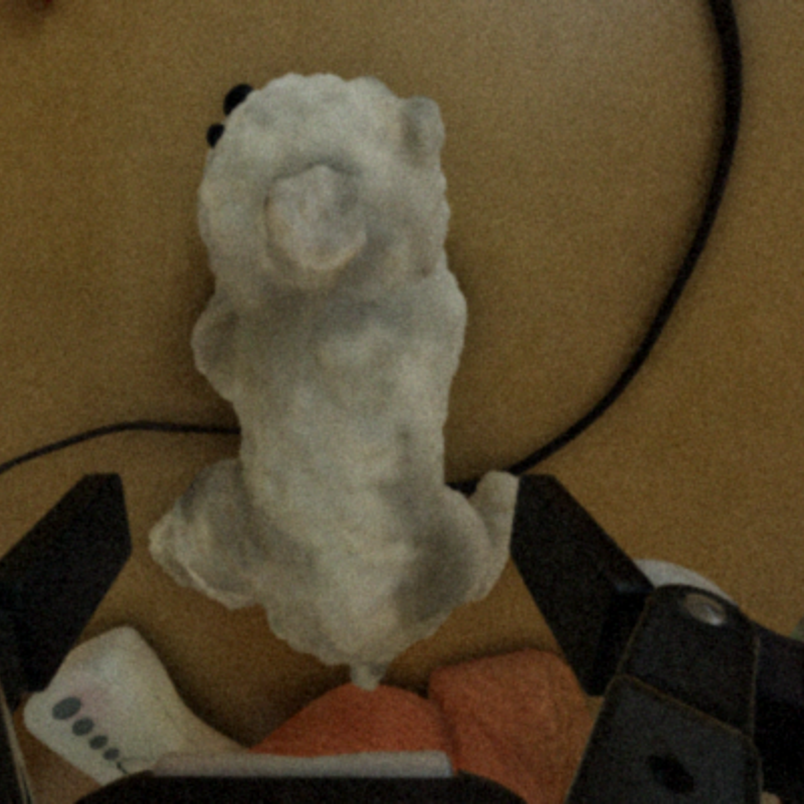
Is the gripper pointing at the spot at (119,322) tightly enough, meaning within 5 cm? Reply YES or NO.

NO

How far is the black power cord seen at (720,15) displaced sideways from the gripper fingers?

Estimate: 12.3 cm right.

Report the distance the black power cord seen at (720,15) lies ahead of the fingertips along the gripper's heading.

Around 7.4 cm forward.

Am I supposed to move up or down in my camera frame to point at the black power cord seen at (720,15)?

Go up to aim at the black power cord seen at (720,15).

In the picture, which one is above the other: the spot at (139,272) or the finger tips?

In the picture, the spot at (139,272) is above the finger tips.

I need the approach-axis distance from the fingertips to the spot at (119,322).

Approx. 8.0 cm.

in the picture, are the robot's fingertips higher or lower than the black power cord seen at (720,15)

In the picture, the robot's fingertips appear lower than the black power cord seen at (720,15).

